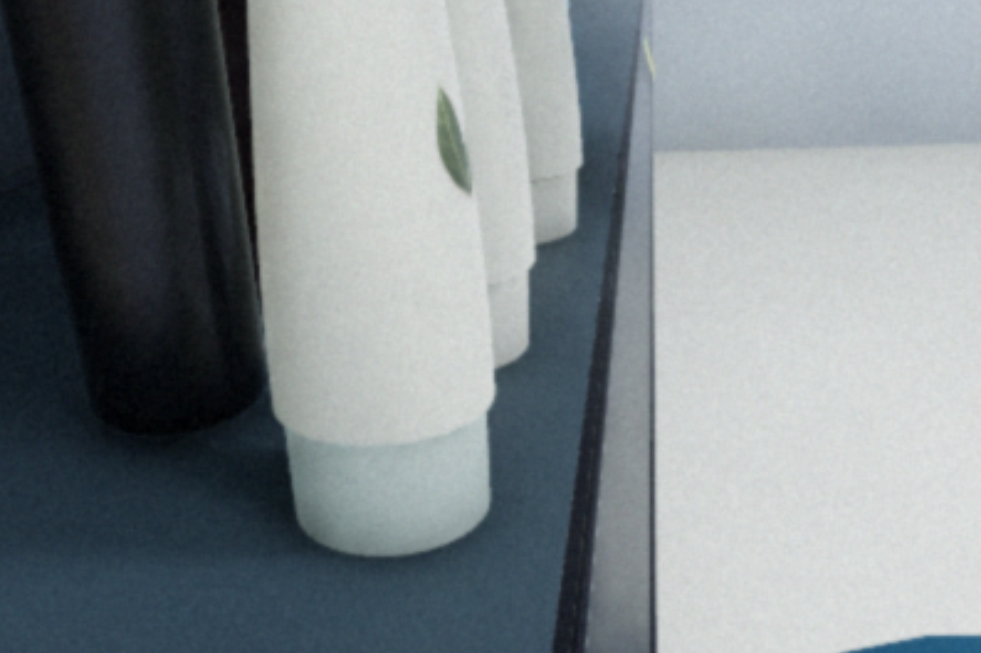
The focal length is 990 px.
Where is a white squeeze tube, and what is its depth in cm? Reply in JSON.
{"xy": [391, 174], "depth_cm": 14.9}
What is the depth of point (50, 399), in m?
0.256
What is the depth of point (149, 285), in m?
0.211
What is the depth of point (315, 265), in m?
0.155
